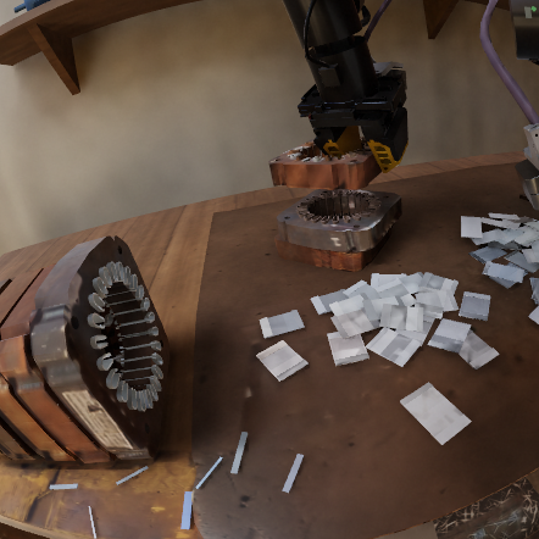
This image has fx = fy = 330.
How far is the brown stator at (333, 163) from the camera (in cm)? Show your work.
Physical span ≈ 11.3 cm
Opposite edges: (269, 167), (377, 162)
Span in the image = √((377 − 269)² + (167 − 162)²) = 108 px
Depth = focal length × physical span ÷ span in the image = 330 × 11.3 ÷ 108 = 34.5 cm
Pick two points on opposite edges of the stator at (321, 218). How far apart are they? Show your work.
Physical span ≈ 13.5 cm
Opposite edges: (277, 216), (394, 222)
Span in the image = √((394 − 277)² + (222 − 216)²) = 117 px
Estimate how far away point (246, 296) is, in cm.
32.4
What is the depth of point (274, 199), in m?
0.60
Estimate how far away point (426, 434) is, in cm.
16.0
